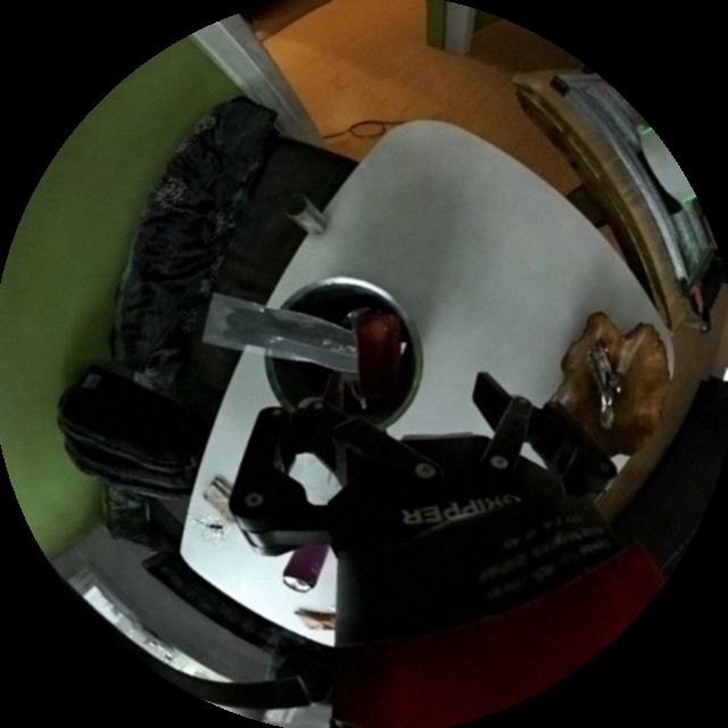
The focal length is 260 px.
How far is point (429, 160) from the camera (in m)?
0.294
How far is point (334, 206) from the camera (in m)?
0.331
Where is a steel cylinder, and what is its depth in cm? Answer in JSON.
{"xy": [303, 206], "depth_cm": 26.2}
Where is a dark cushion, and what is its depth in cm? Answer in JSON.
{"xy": [140, 342], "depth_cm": 52.2}
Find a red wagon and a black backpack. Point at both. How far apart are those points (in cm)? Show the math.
Red wagon: pixel (381, 337), depth ~ 29.3 cm
Black backpack: pixel (139, 435), depth ~ 47.9 cm
Offset across the image ~ 65.5 cm
Depth offset = 47.9 - 29.3 = 18.6 cm
Straight-line distance = sqrt(offset across the image**2 + depth offset**2) = sqrt(65.5**2 + 18.6**2) = 68.1 cm
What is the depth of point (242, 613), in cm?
85.2
